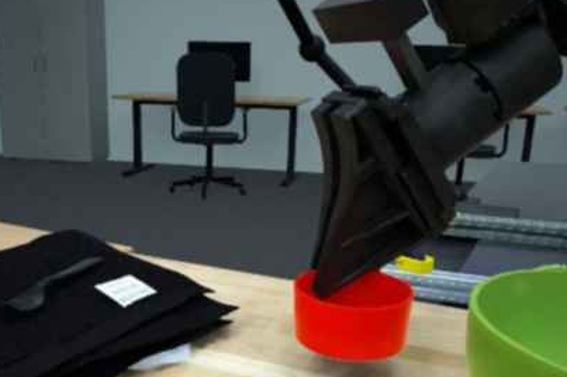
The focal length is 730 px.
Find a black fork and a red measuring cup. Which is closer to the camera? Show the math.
Black fork: at (26, 301), depth ≈ 47.7 cm
Red measuring cup: at (380, 317), depth ≈ 42.6 cm
Comparison: 42.6 < 47.7
Answer: red measuring cup
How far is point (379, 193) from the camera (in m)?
0.468
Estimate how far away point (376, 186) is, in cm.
46.6
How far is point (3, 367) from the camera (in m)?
0.387
